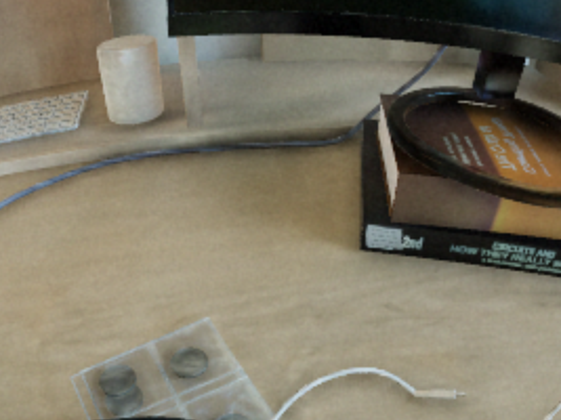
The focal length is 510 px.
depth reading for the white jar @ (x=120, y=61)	52 cm
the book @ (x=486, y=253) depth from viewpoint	38 cm
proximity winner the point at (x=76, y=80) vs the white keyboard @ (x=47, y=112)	The white keyboard @ (x=47, y=112)
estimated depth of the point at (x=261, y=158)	53 cm
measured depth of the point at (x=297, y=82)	67 cm
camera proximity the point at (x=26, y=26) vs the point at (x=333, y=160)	The point at (x=333, y=160)
